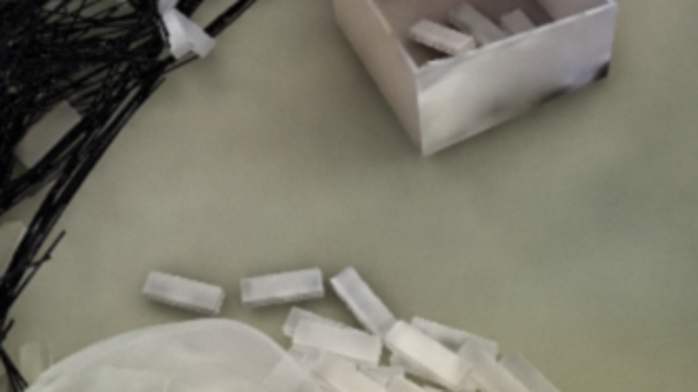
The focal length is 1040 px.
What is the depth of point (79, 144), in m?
0.481
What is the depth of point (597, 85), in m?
0.448
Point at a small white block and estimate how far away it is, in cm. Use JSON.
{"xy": [195, 300], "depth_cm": 41.7}
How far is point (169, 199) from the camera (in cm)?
45.6
